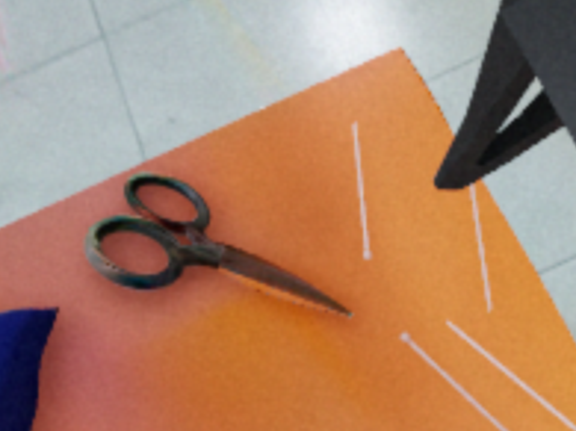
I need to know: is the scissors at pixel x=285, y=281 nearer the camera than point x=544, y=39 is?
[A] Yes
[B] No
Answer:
B
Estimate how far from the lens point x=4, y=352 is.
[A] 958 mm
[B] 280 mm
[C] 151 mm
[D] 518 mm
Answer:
D
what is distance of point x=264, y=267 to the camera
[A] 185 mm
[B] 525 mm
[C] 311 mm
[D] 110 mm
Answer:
B
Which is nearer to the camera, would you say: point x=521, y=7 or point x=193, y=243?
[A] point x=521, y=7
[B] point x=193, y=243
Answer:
A
